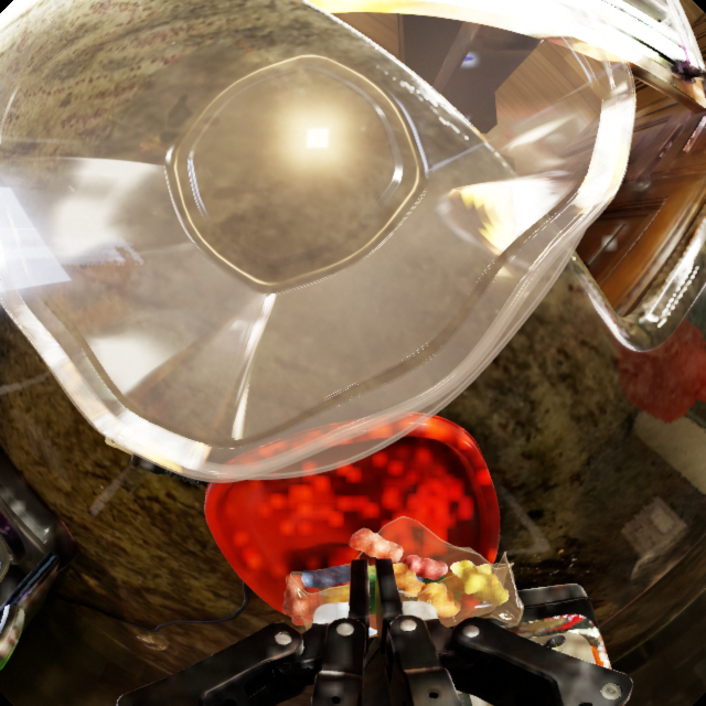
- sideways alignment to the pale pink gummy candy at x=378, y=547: right by 0.6 centimeters
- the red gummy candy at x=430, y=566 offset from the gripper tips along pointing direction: 3.5 centimeters
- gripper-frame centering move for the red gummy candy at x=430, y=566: right by 3.6 centimeters, down by 2.4 centimeters
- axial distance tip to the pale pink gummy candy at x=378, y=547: 3.0 centimeters
